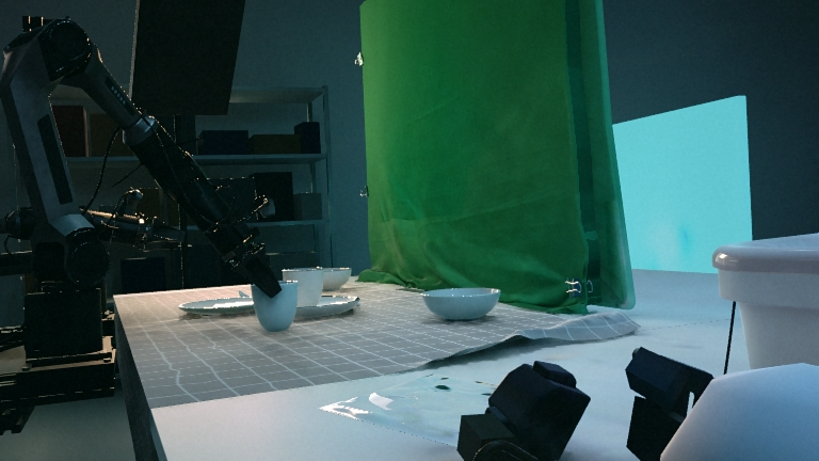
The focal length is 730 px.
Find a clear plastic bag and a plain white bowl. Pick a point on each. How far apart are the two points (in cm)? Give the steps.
Clear plastic bag: pixel (436, 412), depth: about 60.6 cm
Plain white bowl: pixel (475, 305), depth: about 111.9 cm
Gap in the image plane: about 8.6 cm
Depth gap = 111.9 - 60.6 = 51.3 cm
Distance = sqrt(gap in the image plane^2 + depth gap^2) = sqrt(8.6^2 + 51.3^2) = 52.0 cm
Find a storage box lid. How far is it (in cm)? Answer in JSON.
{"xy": [783, 253], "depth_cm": 27.3}
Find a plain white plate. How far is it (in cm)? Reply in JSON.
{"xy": [240, 307], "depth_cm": 136.5}
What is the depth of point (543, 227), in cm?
125.2
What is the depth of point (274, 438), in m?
0.57
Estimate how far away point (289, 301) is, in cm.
113.3
